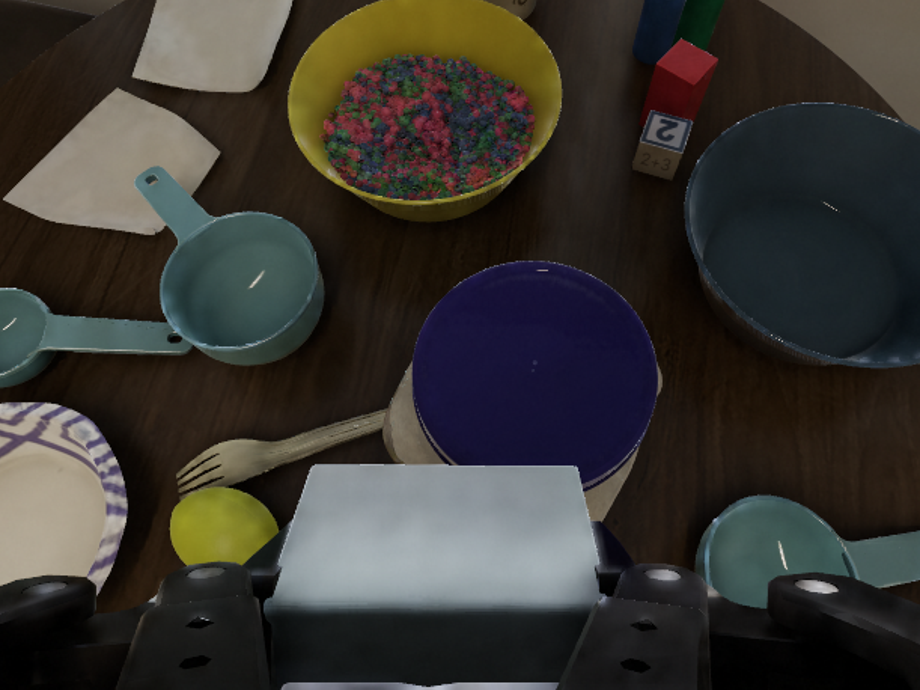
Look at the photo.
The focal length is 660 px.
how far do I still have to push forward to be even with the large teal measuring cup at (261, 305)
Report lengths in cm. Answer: approx. 29 centimeters
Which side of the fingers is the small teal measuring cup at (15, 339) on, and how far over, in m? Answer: left: 0.29 meters
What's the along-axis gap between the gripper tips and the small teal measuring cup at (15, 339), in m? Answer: approx. 0.29 meters
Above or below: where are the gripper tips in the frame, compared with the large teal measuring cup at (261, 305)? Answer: below
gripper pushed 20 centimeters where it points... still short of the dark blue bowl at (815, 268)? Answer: yes
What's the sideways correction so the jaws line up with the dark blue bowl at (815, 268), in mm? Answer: right: 231 millimeters
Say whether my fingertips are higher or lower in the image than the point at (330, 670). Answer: higher
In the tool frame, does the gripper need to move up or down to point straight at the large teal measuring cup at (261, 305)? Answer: up
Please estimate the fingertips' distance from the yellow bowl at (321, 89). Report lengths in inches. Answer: approx. 15 inches
